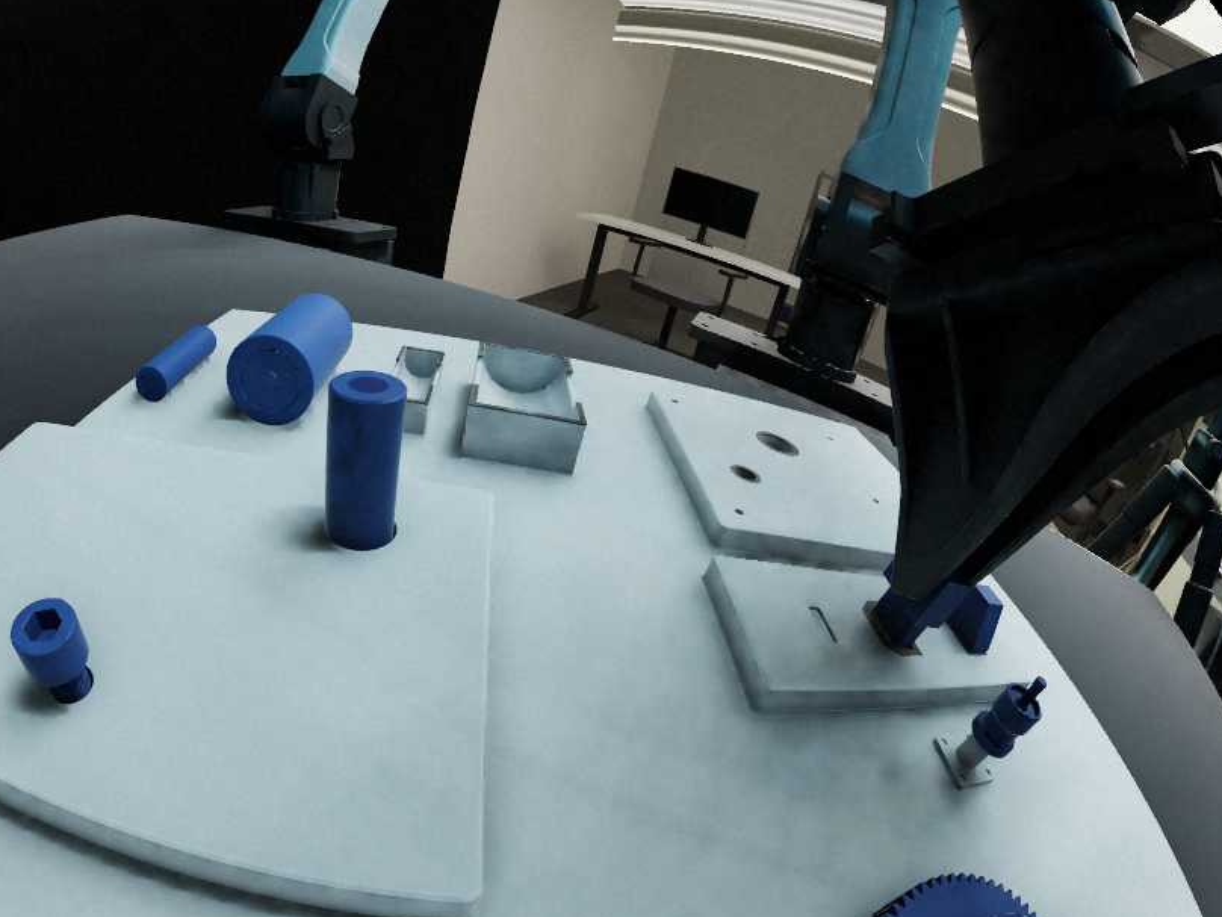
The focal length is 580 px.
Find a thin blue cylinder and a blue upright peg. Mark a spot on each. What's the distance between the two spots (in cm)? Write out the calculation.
Thin blue cylinder: pixel (182, 354), depth ≈ 19.0 cm
Blue upright peg: pixel (353, 447), depth ≈ 10.8 cm
Gap across the image ≈ 11.3 cm
Depth gap = 19.0 - 10.8 = 8.2 cm
Distance = √(gap across the image² + depth gap²) = √(11.3² + 8.2²) = 14.0 cm
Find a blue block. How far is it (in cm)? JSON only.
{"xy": [945, 595], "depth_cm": 12.5}
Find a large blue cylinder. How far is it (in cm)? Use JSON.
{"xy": [257, 380], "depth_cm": 17.5}
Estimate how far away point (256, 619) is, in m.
0.099
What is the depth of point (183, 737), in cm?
7.4
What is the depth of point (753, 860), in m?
0.090
